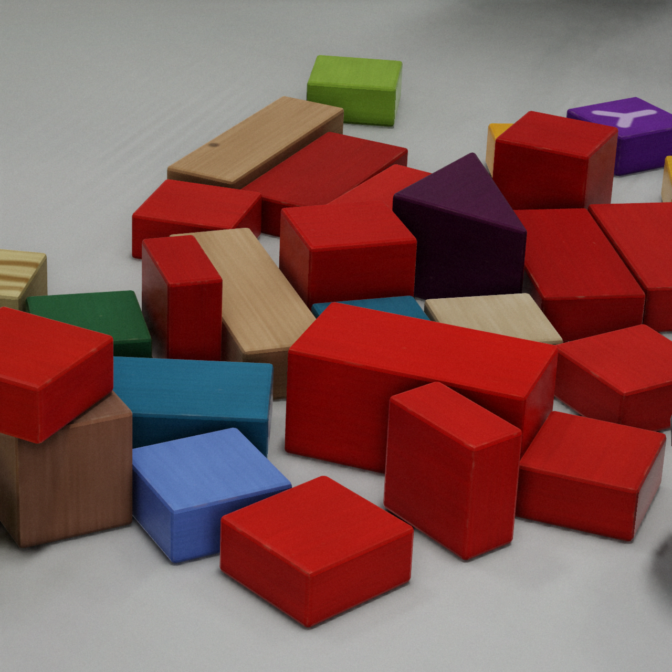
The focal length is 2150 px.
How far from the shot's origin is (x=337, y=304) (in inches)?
20.69

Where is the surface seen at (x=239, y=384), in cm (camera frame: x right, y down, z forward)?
(-2.3, 1.2, 51.6)

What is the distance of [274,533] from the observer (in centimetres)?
45.4

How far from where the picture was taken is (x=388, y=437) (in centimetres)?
48.5

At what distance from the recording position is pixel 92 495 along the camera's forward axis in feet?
1.55

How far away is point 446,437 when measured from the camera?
18.40 inches

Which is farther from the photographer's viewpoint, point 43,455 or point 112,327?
point 112,327

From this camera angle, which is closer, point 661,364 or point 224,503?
point 224,503

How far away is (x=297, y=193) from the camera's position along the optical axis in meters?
0.63

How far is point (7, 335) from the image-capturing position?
0.47m

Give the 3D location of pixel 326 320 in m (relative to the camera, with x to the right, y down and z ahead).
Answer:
(-0.002, -0.004, 0.517)

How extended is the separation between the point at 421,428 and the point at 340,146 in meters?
0.21

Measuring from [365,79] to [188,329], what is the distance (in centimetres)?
20.7

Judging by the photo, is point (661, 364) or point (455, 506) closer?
point (455, 506)

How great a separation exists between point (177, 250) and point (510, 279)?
92mm

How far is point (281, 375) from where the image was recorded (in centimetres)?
53.6

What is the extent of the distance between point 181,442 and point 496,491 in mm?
73
